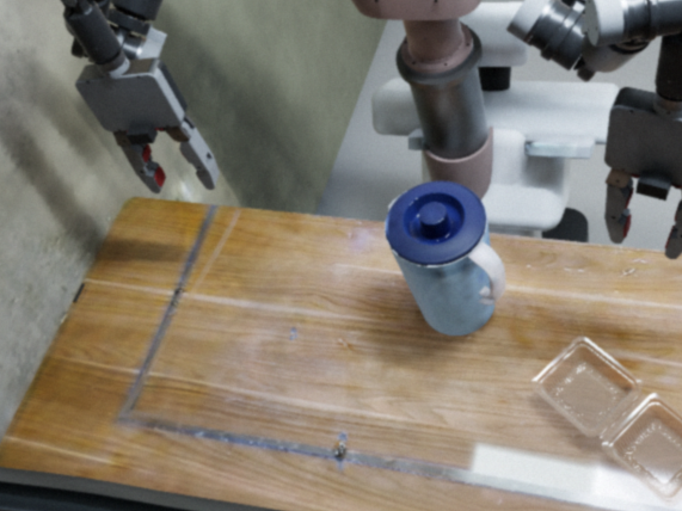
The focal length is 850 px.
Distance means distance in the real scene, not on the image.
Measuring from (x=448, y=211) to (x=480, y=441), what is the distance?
379mm

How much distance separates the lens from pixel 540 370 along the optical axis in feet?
4.667

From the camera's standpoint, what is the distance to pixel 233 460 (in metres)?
1.480

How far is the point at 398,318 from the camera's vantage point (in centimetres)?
154.8

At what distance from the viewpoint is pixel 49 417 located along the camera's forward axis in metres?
1.625

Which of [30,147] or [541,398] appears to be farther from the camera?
[30,147]

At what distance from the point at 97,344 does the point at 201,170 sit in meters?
0.451

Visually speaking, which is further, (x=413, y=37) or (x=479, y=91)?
(x=479, y=91)

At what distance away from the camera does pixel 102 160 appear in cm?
179.7

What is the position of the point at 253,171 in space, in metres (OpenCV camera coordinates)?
(-0.245, -0.238, 2.404)

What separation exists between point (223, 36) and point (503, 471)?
1.351 metres

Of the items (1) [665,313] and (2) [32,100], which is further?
(2) [32,100]

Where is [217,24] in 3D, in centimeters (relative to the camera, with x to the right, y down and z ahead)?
(-31.1, -58.4, 214.9)

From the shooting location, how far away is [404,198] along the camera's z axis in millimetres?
1349

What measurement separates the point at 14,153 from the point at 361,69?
1702mm

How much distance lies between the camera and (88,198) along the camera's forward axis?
1.773 m

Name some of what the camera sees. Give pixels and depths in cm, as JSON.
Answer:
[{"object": "clear plastic container", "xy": [588, 399], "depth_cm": 137.3}, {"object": "light blue pitcher", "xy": [454, 287], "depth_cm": 133.4}, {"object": "blue pitcher lid", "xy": [452, 228], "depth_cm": 131.9}]

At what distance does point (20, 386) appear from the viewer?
165.6 centimetres
